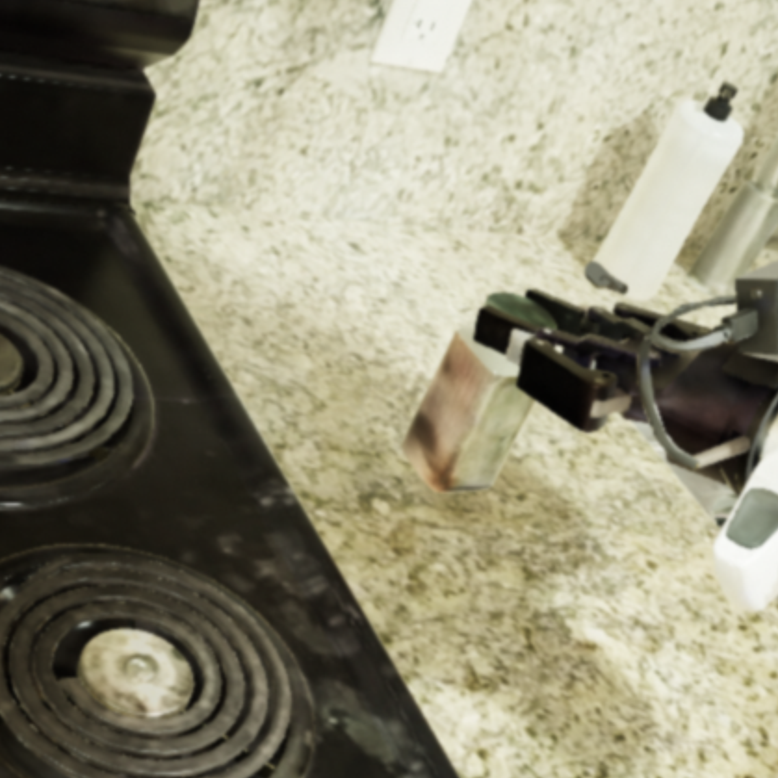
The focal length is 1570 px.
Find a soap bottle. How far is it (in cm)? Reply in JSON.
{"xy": [624, 253], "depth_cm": 139.3}
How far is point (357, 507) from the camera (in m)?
1.010
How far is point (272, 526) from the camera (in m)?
0.866
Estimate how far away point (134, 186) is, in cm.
121.9
